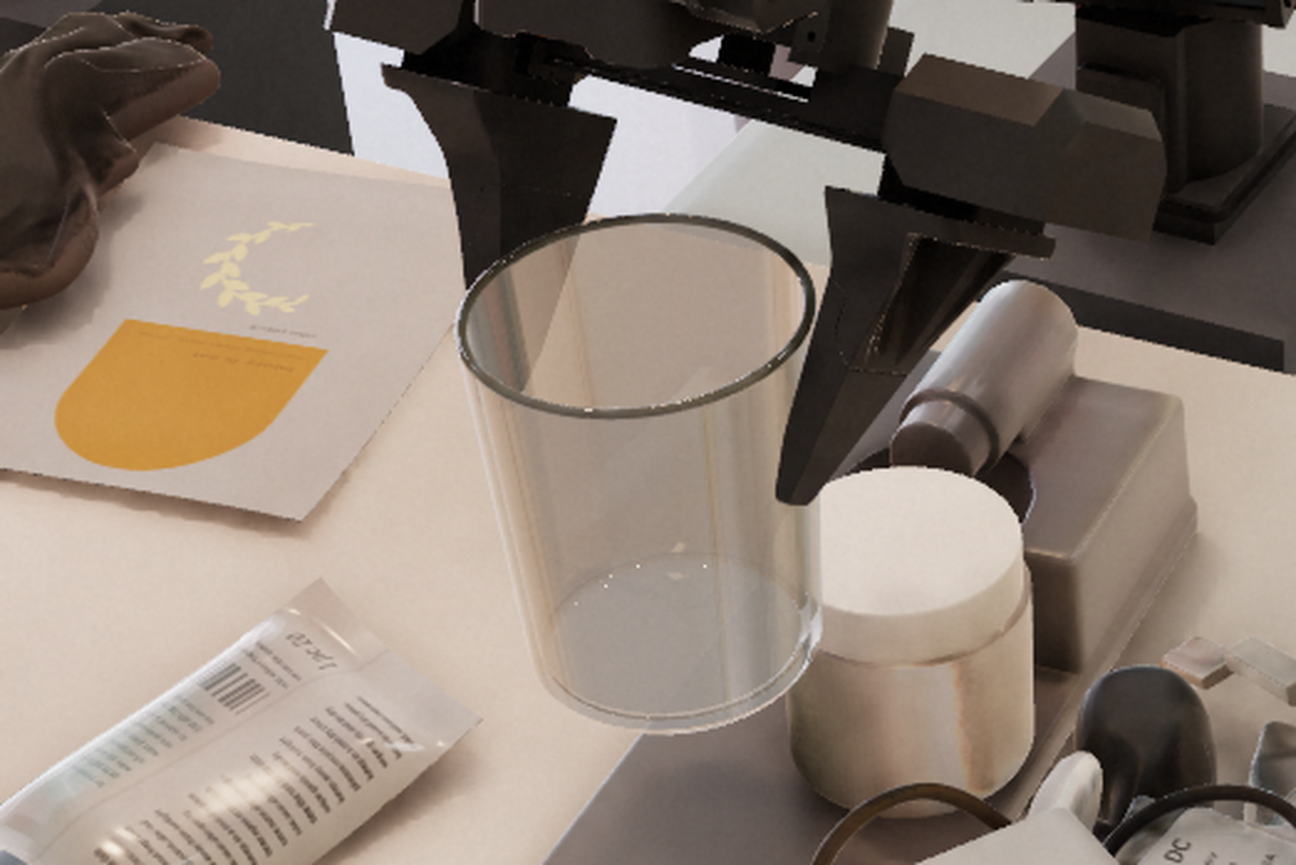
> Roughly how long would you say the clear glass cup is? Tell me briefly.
11.6 cm.
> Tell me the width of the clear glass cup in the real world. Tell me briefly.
Best guess: 6.3 cm.
